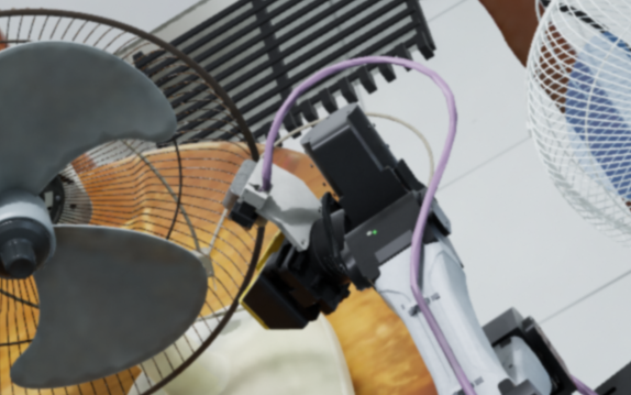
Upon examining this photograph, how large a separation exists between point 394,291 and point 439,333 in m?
0.076

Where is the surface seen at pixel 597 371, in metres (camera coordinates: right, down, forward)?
(0.316, 0.195, 4.608)

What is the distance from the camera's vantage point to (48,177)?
3.422 m

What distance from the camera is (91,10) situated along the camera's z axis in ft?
17.727

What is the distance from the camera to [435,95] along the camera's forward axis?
5064 mm

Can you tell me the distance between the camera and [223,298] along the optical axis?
12.562ft

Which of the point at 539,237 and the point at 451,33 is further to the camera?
the point at 451,33

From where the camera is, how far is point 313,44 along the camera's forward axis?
5257mm

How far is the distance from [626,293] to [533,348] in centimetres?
133.8

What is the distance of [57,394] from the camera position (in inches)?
152.31

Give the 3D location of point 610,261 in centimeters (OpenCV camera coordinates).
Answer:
(33.8, 7.3, 471.0)

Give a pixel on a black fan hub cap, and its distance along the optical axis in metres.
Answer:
[12, 249], 3.389 metres

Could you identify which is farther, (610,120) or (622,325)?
(622,325)

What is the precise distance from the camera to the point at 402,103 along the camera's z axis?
508.6 centimetres

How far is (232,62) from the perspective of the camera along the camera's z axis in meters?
5.324

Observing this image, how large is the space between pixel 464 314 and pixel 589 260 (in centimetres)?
158.7

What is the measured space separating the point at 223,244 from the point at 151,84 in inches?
20.27

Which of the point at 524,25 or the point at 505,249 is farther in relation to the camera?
the point at 505,249
